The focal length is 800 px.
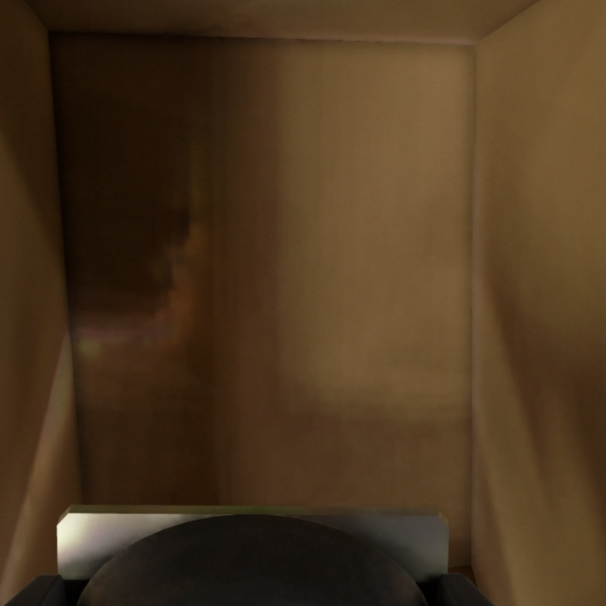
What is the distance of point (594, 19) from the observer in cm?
15.3

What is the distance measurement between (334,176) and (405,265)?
0.036 metres

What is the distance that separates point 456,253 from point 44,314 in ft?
0.412

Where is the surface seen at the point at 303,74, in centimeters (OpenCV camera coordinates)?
(0.0, -7.0, 24.3)

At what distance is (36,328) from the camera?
216 millimetres

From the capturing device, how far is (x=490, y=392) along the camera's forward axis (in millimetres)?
228

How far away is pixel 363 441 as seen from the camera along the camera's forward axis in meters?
0.258

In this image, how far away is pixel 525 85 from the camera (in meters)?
0.194

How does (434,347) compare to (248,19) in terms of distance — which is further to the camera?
(434,347)

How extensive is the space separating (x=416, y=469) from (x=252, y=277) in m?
0.083

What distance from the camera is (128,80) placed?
24.2 cm

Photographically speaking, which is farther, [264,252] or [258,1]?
[264,252]

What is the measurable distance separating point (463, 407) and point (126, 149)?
134mm

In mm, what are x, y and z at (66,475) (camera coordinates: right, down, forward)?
(-72, 52, 241)

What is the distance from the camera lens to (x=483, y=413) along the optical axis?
0.239 meters

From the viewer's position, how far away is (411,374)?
0.839ft

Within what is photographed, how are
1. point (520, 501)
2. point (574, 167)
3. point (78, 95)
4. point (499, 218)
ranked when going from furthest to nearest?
point (78, 95), point (499, 218), point (520, 501), point (574, 167)

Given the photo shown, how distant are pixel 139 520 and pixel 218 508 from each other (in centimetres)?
1.0

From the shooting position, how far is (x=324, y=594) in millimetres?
88

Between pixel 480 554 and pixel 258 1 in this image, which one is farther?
pixel 480 554

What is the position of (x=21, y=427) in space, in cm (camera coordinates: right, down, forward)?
(-7.2, 3.2, 20.2)

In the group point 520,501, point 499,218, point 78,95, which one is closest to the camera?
point 520,501

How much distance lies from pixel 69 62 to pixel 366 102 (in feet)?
0.297
